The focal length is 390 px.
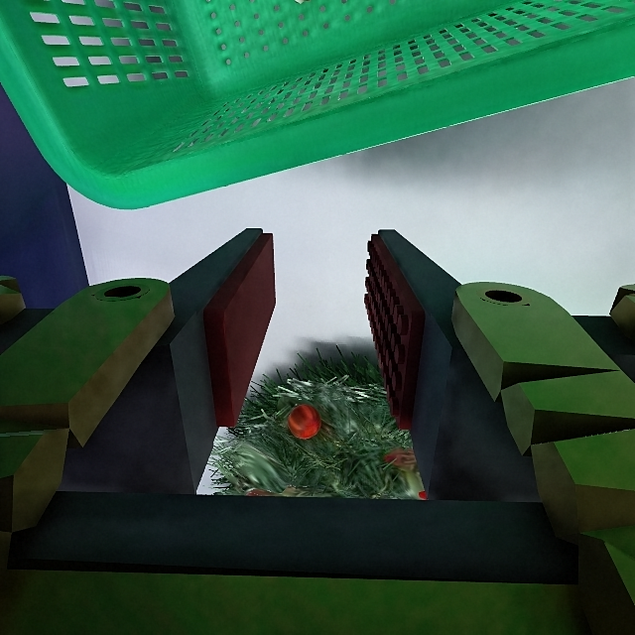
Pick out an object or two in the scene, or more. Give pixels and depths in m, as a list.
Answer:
- red berry [303,419]: 0.263 m
- green plastic basket [124,155]: 0.172 m

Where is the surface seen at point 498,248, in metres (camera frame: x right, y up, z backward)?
(0.119, 0.045, -0.252)

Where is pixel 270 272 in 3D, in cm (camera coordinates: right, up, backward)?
(-1.2, 1.2, -10.2)

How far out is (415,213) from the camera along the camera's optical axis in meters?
0.250

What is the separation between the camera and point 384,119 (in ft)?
0.431

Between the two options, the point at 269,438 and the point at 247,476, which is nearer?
the point at 269,438

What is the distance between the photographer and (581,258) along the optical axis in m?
0.247

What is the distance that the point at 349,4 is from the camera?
0.198m

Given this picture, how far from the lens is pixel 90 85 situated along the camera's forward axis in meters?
0.166

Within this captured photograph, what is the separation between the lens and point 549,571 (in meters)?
0.022

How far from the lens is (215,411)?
0.063 m

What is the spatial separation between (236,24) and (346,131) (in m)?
0.135

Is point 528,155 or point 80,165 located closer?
point 80,165

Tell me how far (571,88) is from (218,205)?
0.210m

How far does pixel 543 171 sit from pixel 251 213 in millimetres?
183

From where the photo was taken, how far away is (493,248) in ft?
0.830

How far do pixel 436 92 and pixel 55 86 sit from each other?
146 mm

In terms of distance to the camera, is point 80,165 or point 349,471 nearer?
point 80,165
